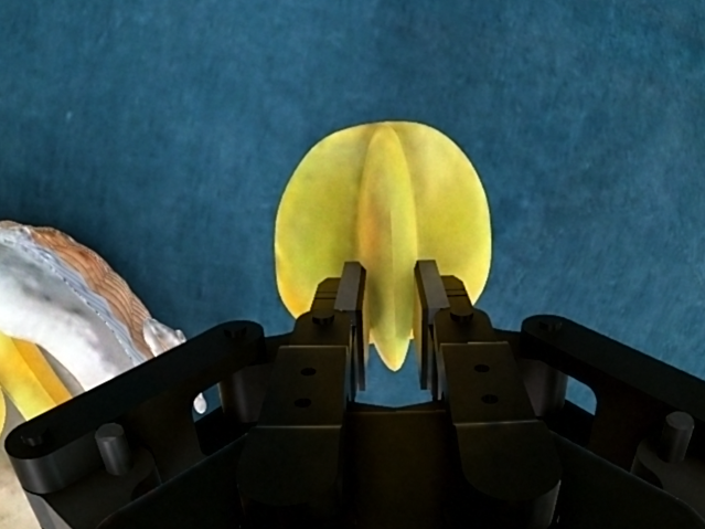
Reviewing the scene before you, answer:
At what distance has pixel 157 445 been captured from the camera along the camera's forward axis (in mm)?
91

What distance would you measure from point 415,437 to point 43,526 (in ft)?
0.21

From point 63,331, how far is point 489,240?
167 mm

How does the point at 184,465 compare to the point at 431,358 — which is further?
the point at 431,358

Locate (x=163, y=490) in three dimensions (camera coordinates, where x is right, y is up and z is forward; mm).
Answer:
(-26, -31, 68)

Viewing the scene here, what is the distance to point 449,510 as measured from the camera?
6.3cm

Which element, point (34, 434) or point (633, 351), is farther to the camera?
point (633, 351)

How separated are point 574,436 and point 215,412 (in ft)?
0.26

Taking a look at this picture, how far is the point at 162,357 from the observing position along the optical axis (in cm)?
10.2

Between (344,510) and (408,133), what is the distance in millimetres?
110

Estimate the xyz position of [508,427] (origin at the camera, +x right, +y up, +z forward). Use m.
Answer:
(0.020, -0.021, 0.066)

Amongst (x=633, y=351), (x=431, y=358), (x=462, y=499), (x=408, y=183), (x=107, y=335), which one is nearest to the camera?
(x=462, y=499)

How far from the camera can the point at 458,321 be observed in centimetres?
11.3

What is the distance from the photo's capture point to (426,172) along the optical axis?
0.495ft

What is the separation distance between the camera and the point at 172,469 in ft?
0.31

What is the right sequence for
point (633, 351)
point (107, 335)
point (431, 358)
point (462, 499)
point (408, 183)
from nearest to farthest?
point (462, 499)
point (633, 351)
point (431, 358)
point (408, 183)
point (107, 335)

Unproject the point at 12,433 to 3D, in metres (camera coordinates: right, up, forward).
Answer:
(-0.057, -0.029, 0.076)

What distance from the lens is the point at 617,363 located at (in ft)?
0.30

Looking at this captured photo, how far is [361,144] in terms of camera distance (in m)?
0.15

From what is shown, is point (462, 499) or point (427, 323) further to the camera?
point (427, 323)

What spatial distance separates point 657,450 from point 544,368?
0.104 feet

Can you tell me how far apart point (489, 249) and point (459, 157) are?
3.2 centimetres

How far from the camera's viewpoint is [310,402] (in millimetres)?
79
